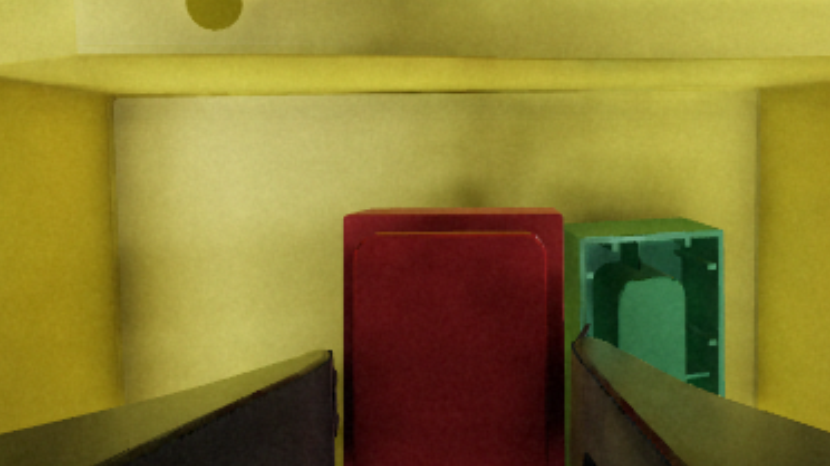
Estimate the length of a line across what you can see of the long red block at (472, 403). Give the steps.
Real size ~ 3.1 cm
Edges: (343, 403), (564, 403)
Size in the image = 564 - 343 = 221 px
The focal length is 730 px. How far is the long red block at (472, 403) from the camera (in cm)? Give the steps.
Distance from the camera = focal length * real size / size in the image = 730 * 3.1 / 221 = 10.2 cm
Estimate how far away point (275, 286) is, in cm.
15.2
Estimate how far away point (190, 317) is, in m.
0.149
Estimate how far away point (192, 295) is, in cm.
14.9
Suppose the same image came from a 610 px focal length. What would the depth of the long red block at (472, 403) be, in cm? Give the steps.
Distance from the camera = focal length * real size / size in the image = 610 * 3.1 / 221 = 8.6 cm
